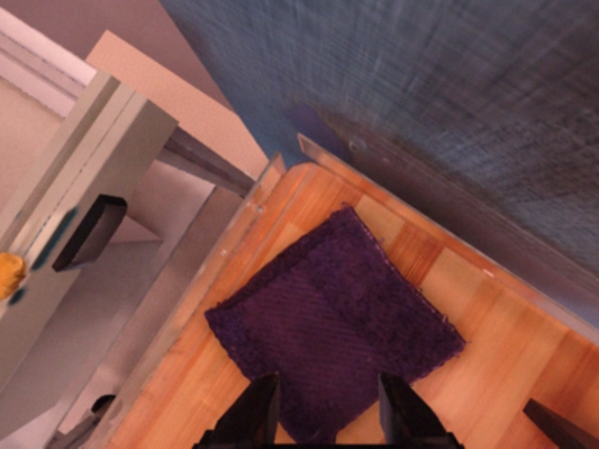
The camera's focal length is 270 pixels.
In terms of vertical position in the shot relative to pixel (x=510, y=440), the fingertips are further up.
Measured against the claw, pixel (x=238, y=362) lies left.
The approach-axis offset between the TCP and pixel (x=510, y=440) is 0.028 meters.
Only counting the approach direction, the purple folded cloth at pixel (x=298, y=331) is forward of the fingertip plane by 0.019 meters.
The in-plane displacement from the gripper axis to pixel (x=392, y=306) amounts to 0.037 meters right and 0.037 meters up.
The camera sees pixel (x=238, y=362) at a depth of 0.153 meters.
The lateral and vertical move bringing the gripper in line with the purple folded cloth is 0.017 meters left and 0.022 meters up.
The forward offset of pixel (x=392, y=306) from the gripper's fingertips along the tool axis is 0.018 meters.
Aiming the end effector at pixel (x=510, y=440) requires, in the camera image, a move down.
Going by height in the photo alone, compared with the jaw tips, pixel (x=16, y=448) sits lower.
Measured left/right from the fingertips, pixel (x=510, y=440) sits 0.110 meters right.
